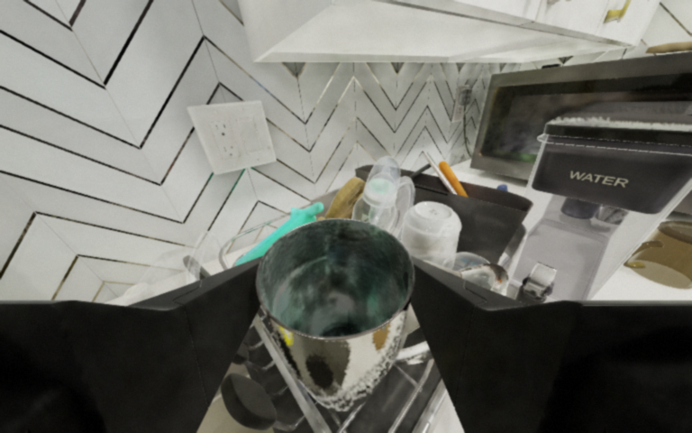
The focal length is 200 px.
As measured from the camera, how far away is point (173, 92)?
33.5 centimetres

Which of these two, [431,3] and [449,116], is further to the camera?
[449,116]

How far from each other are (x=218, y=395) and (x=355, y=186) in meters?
0.531

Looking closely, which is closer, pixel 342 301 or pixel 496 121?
pixel 342 301

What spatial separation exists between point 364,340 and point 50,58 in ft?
1.623

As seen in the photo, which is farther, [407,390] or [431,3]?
[407,390]

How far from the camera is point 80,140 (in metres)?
0.300

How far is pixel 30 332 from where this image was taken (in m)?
0.033

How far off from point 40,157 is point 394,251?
0.497 metres

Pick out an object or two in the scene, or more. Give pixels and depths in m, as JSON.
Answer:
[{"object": "water dispenser", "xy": [635, 128], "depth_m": 0.195}, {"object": "cup", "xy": [359, 309], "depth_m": 0.155}]

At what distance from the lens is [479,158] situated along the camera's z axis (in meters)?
0.760

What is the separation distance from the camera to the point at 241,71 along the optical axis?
1.227 ft

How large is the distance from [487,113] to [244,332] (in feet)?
2.935

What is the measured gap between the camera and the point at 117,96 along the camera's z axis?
0.304 m

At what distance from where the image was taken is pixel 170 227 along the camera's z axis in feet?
1.325

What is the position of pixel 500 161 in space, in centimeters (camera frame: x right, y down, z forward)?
(53.6, -19.2, 70.9)

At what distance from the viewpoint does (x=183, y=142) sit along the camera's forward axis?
36.5cm

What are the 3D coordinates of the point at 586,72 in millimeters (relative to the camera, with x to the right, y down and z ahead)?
(586, -351, 499)
